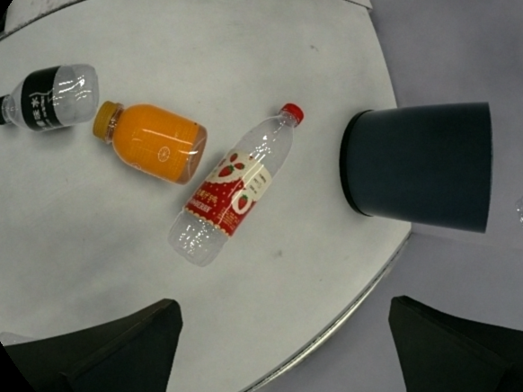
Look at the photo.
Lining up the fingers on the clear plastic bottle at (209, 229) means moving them 7 cm to the left and 3 cm up.
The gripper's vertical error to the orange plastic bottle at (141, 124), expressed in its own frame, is 12 cm up.
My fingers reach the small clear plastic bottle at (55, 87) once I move 19 cm to the left, 14 cm up and 1 cm forward.
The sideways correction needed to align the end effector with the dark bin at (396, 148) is 18 cm to the right.
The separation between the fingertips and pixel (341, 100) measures 40 cm.
